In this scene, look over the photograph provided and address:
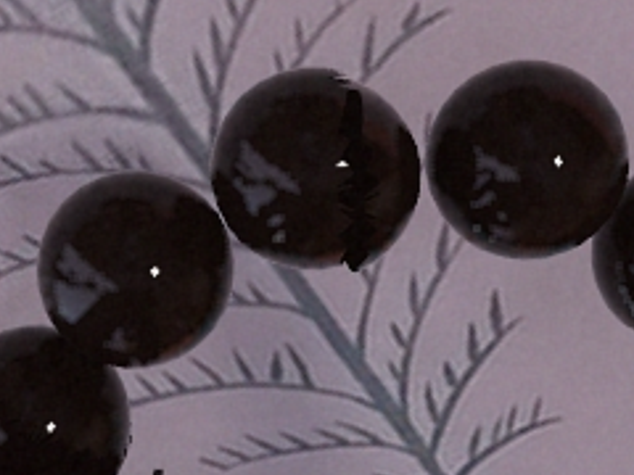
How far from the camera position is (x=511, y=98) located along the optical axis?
0.453 feet

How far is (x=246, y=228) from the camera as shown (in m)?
0.137

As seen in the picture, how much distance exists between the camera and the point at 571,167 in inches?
5.39

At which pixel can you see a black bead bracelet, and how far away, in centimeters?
(534,180), 13.7 centimeters

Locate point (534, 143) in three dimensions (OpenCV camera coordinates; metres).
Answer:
(0.016, -0.007, 0.136)

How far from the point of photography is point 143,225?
0.447ft

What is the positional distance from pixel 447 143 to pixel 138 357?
1.12 inches

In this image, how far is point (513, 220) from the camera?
0.138 m

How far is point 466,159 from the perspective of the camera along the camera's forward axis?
13.8 centimetres

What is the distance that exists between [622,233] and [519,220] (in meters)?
0.013

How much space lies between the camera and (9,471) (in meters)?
0.140

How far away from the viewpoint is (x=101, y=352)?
0.139m

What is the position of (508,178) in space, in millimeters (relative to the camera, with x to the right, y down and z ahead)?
(14, -4, 137)
